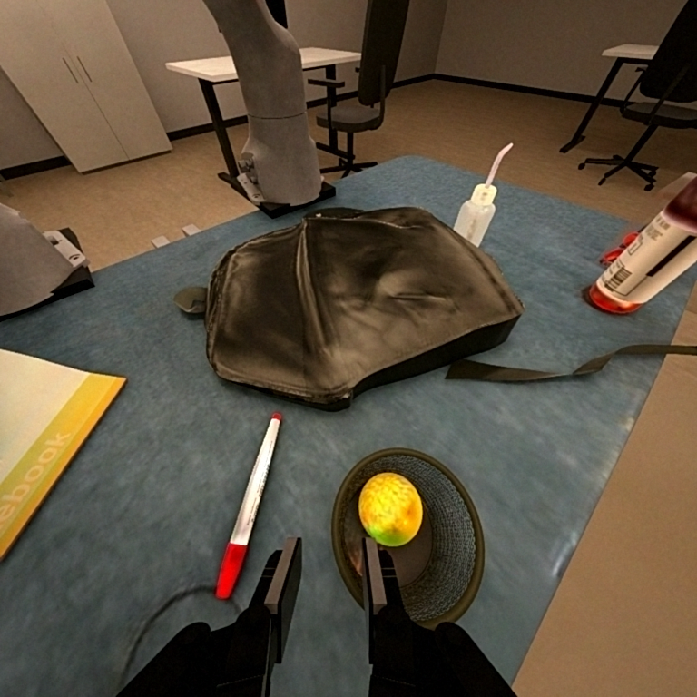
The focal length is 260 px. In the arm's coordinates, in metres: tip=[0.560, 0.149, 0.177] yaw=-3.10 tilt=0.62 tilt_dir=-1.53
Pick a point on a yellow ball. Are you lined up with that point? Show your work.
Yellow ball: pixel (395, 515)
Spot straight below the gripper: (338, 553)
Offset right in the image ≈ 0.043 m
Offset up in the image ≈ 0.024 m
Image right, in the arm's axes = (cos(yaw), sin(yaw)) = (cos(-3.10), sin(-3.10)) = (-0.999, -0.042)
Image up, in the arm's axes = (-sin(yaw), cos(yaw)) = (0.042, -0.999)
Move = offset right · image right + offset up · image up = 0.043 · (-0.999, -0.042) + 0.024 · (0.042, -0.999) = (-0.042, -0.026) m
New position = tip + move = (0.560, 0.149) + (-0.042, -0.026) = (0.518, 0.123) m
Distance to move = √((-0.042)² + (-0.026)²) = 0.049 m
Lined up (within 0.02 m)? 0.049 ≥ 0.02, so no
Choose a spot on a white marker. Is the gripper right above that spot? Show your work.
White marker: pixel (257, 479)
Spot straight below the gripper: (338, 553)
Offset right in the image ≈ -0.077 m
Offset up in the image ≈ 0.054 m
Image right, in the arm's axes = (cos(yaw), sin(yaw)) = (cos(-3.10), sin(-3.10)) = (-0.999, -0.042)
Image up, in the arm's axes = (-sin(yaw), cos(yaw)) = (0.042, -0.999)
Move = offset right · image right + offset up · image up = -0.077 · (-0.999, -0.042) + 0.054 · (0.042, -0.999) = (0.079, -0.051) m
New position = tip + move = (0.560, 0.149) + (0.079, -0.051) = (0.639, 0.098) m
Distance to move = √(0.079² + (-0.051)²) = 0.094 m
Lined up (within 0.02 m)? 0.094 ≥ 0.02, so no
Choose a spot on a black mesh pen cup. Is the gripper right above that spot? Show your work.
Black mesh pen cup: pixel (416, 562)
Spot straight below the gripper: (338, 553)
Offset right in the image ≈ 0.064 m
Offset up in the image ≈ -0.006 m
Image right, in the arm's axes = (cos(yaw), sin(yaw)) = (cos(-3.10), sin(-3.10)) = (-0.999, -0.042)
Image up, in the arm's axes = (-sin(yaw), cos(yaw)) = (0.042, -0.999)
Move = offset right · image right + offset up · image up = 0.064 · (-0.999, -0.042) + (-0.006) · (0.042, -0.999) = (-0.064, 0.003) m
New position = tip + move = (0.560, 0.149) + (-0.064, 0.003) = (0.496, 0.152) m
Distance to move = √((-0.064)² + 0.003²) = 0.064 m
Lined up (within 0.02 m)? 0.064 ≥ 0.02, so no
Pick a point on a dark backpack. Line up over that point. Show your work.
Dark backpack: pixel (394, 317)
Spot straight below the gripper: (338, 553)
Offset right in the image ≈ 0.061 m
Offset up in the image ≈ 0.217 m
Image right, in the arm's axes = (cos(yaw), sin(yaw)) = (cos(-3.10), sin(-3.10)) = (-0.999, -0.042)
Image up, in the arm's axes = (-sin(yaw), cos(yaw)) = (0.042, -0.999)
Move = offset right · image right + offset up · image up = 0.061 · (-0.999, -0.042) + 0.217 · (0.042, -0.999) = (-0.052, -0.219) m
New position = tip + move = (0.560, 0.149) + (-0.052, -0.219) = (0.508, -0.070) m
Distance to move = √((-0.052)² + (-0.219)²) = 0.225 m
Lined up already (within 0.02 m)? 0.225 ≥ 0.02, so no
